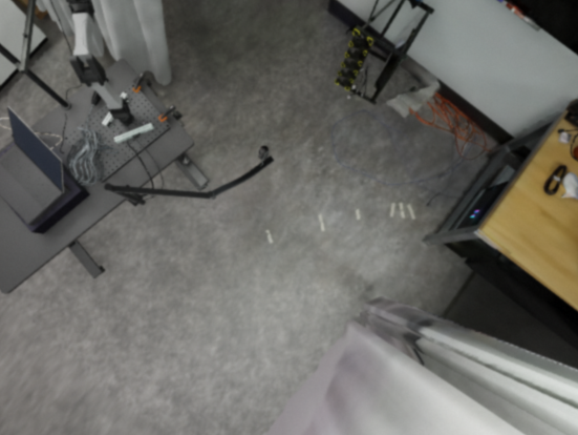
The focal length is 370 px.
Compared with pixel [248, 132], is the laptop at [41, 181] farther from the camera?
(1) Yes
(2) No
2

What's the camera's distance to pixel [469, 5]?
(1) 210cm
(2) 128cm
1

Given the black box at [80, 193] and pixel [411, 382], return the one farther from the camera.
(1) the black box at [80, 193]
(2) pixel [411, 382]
1

